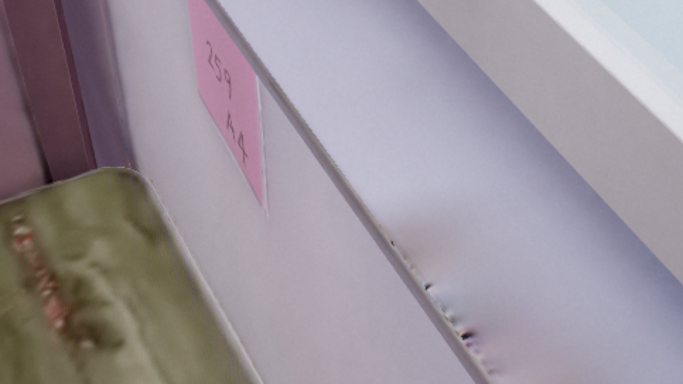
<question>From where this photo was taken, how far away is the surface at (27,115) (m)?</question>
<answer>1.39</answer>
<question>In terms of depth, which comes first from the camera: the surface at (338,23) or the surface at (28,307)?</question>
<answer>surface at (338,23)</answer>
<question>Need depth of the surface at (235,21) from the camera. [m]</question>
<answer>0.85</answer>
<question>What's the range from the camera to the surface at (160,266) (m)?</question>
<answer>1.37</answer>
<question>how about the surface at (24,151), is it farther than 3 m from the camera</question>
<answer>no</answer>
